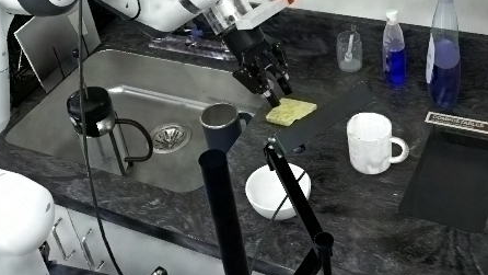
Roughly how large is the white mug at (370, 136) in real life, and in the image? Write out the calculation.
Physical size ≈ 11.3 cm
Edge pixels: (358, 114), (387, 168)
Size in pixels = √((387 - 358)² + (168 - 114)²) = 61 px
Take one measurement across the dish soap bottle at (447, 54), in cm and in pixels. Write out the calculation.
Physical size ≈ 6.5 cm
Edge pixels: (427, 54), (459, 54)
Size in pixels = 459 - 427 = 32 px
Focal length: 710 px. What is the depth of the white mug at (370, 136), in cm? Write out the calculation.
Distance = focal length · physical size / size in pixels = 710 · 11.3 / 61 = 131.5 cm
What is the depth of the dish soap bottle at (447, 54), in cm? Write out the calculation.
Distance = focal length · physical size / size in pixels = 710 · 6.5 / 32 = 144.2 cm
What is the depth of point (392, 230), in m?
1.21
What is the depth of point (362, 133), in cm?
135.9
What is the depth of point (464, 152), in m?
1.57
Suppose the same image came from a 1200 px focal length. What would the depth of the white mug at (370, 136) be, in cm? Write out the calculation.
Distance = focal length · physical size / size in pixels = 1200 · 11.3 / 61 = 222.3 cm
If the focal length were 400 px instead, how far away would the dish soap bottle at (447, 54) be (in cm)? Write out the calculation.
Distance = focal length · physical size / size in pixels = 400 · 6.5 / 32 = 81.2 cm
